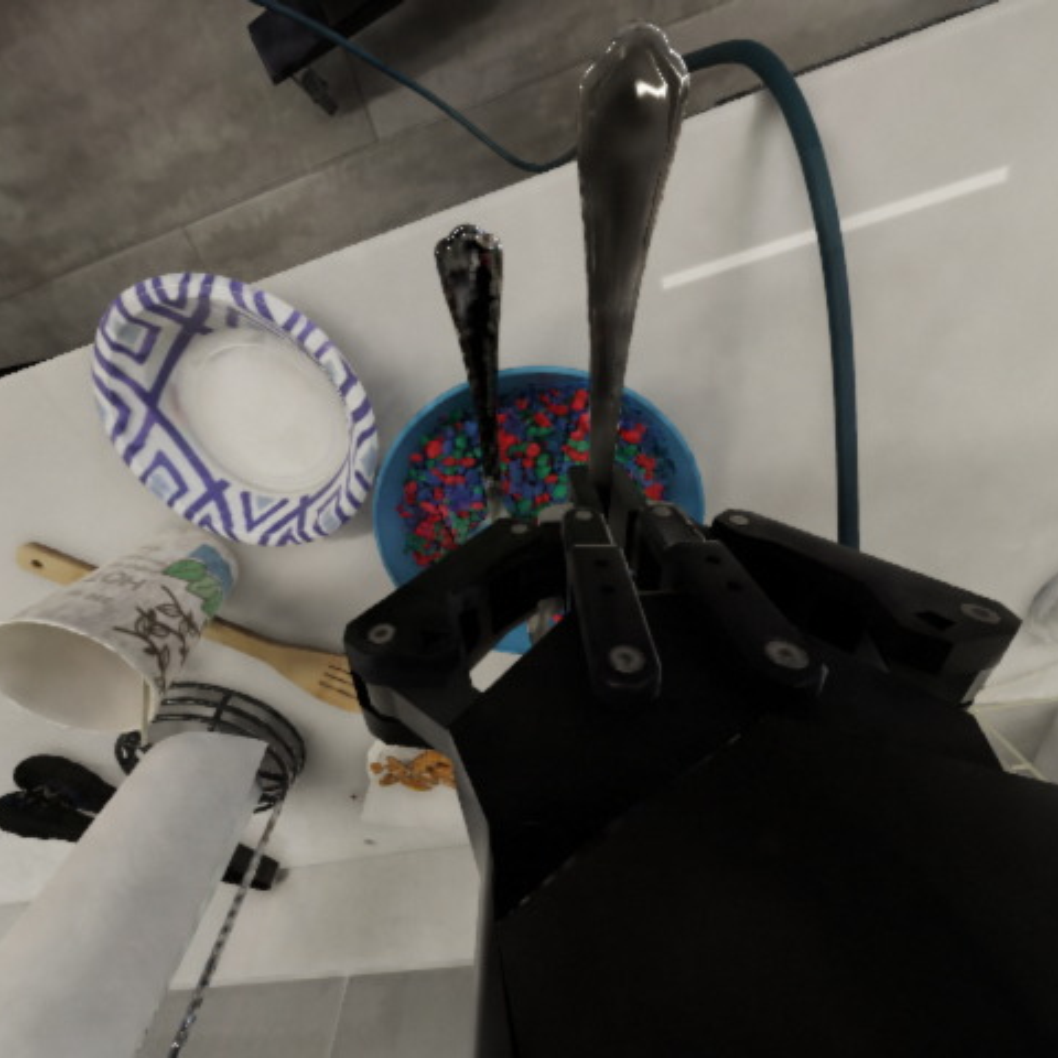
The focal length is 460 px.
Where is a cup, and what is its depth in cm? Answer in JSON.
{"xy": [137, 627], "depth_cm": 24.6}
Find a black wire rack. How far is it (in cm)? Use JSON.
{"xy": [270, 799], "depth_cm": 44.2}
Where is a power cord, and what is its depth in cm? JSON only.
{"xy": [810, 148], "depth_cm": 18.8}
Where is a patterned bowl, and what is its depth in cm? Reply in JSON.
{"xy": [166, 353], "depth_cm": 25.2}
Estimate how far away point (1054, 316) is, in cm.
24.5
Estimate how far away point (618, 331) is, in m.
0.13
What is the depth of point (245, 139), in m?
0.89
